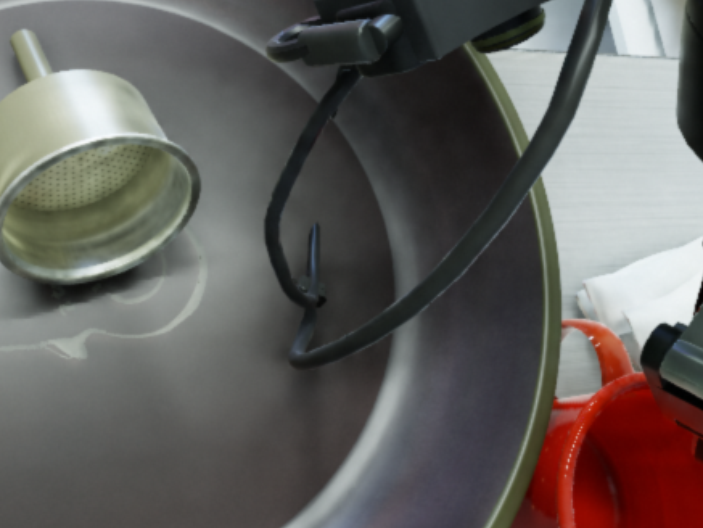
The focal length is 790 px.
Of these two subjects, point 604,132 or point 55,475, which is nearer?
point 55,475

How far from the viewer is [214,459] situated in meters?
0.29

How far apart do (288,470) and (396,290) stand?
8.7cm

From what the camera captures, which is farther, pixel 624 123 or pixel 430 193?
pixel 624 123

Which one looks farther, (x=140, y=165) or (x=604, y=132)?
(x=604, y=132)

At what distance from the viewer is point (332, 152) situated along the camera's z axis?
0.34 meters

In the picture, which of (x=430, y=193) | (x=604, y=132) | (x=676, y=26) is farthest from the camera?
(x=676, y=26)

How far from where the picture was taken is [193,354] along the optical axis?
29.3 centimetres

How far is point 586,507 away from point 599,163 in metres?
0.17

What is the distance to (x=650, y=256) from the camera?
1.275ft

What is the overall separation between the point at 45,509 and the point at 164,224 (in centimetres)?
10.5

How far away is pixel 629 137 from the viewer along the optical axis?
41.2cm

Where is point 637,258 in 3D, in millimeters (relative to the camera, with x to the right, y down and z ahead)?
(139, -3, 393)

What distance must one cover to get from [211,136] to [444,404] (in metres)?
0.14

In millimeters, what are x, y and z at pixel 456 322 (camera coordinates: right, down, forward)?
(42, 24, 324)

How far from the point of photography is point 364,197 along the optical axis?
34.0 cm

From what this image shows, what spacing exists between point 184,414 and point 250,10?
0.569ft

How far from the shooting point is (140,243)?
0.28m

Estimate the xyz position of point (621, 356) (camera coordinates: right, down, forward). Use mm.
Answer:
(98, 33, 294)

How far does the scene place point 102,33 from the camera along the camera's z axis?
31.3 centimetres

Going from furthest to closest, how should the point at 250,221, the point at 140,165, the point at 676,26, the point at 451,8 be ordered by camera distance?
the point at 676,26, the point at 250,221, the point at 140,165, the point at 451,8

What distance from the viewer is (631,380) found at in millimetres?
272

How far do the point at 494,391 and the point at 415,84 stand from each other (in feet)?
0.43
